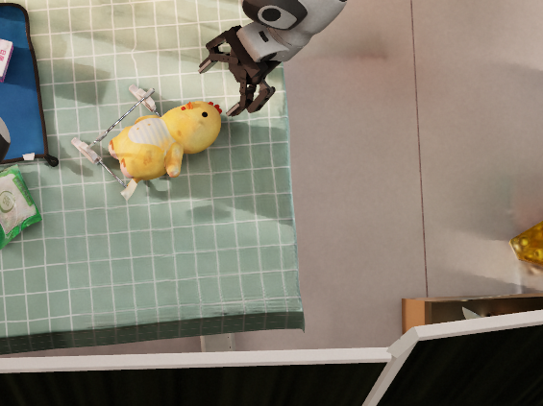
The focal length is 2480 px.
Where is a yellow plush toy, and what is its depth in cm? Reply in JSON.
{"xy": [141, 147], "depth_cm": 437.0}
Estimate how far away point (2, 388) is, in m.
3.51
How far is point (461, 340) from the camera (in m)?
3.44
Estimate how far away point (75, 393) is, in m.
3.59
